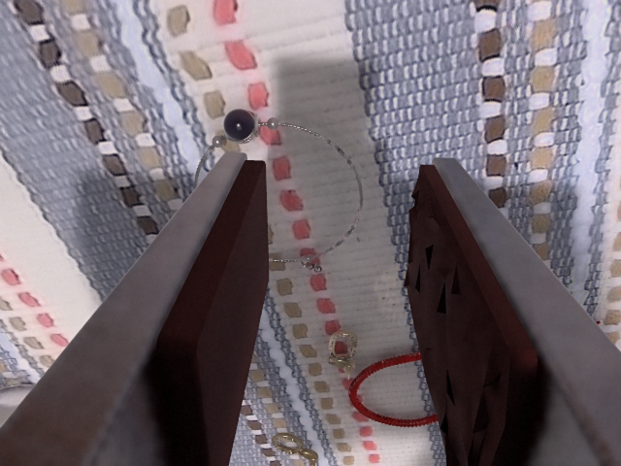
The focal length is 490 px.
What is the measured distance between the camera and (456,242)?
51 mm

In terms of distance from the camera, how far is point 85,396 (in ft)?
0.100

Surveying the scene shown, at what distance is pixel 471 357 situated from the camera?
0.044 metres

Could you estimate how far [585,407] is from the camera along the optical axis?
0.099 feet

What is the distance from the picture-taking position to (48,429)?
0.093 feet

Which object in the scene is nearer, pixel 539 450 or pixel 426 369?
pixel 539 450

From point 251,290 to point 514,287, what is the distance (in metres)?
0.033

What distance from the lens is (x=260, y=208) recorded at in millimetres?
69

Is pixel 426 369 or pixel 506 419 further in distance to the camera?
pixel 426 369

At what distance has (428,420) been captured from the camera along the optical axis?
0.782 feet

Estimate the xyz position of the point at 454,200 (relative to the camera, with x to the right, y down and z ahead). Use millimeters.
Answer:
(18, -4, 60)

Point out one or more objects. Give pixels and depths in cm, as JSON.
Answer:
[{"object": "small gold earring", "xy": [306, 453], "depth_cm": 26.4}, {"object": "red string bracelet", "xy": [357, 382], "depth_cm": 22.4}, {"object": "silver chain", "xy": [241, 128], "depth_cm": 14.8}]

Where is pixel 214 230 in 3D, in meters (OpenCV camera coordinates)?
(-0.010, 0.000, 0.052)

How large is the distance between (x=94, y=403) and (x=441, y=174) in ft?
0.173

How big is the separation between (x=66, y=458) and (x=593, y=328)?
37 millimetres

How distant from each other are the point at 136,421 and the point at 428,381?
3.8 centimetres

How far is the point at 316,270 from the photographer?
0.619ft
